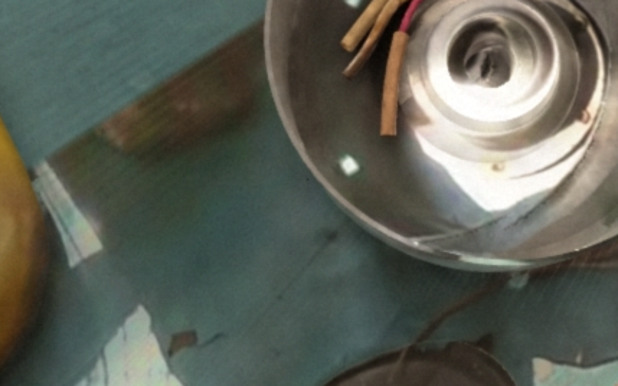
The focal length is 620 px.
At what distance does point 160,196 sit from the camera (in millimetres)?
210

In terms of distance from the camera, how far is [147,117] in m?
0.217

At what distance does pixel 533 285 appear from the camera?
0.610 feet

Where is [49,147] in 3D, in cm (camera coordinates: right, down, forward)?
(-8.4, -1.3, 21.9)

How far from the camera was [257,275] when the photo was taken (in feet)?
0.654

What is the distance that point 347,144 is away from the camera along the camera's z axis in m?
0.202

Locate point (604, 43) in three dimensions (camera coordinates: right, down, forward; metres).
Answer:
(0.096, -0.048, 0.198)

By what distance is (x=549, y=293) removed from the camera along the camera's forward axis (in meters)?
0.185

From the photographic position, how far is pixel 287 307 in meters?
0.196

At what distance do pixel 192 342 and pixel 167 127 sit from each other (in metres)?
0.071

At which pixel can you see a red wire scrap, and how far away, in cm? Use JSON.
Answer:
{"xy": [402, 42], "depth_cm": 19.8}

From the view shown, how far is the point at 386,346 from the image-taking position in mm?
188
